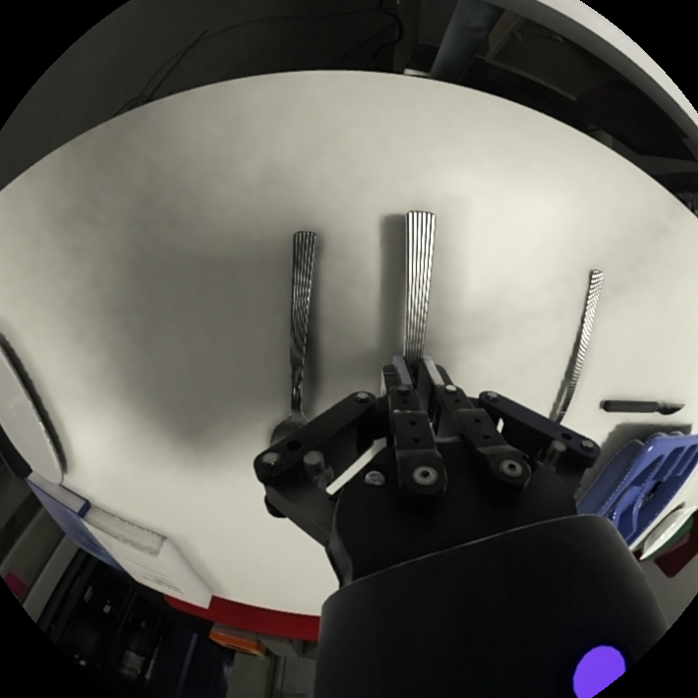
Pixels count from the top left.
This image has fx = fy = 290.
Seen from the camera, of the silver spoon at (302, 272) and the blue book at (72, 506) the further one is the blue book.
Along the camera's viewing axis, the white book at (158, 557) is 266 millimeters out.
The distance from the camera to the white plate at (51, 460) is 255 millimeters.
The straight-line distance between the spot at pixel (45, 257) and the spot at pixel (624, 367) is 553 millimeters.
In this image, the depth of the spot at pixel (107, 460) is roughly 246 millimeters.
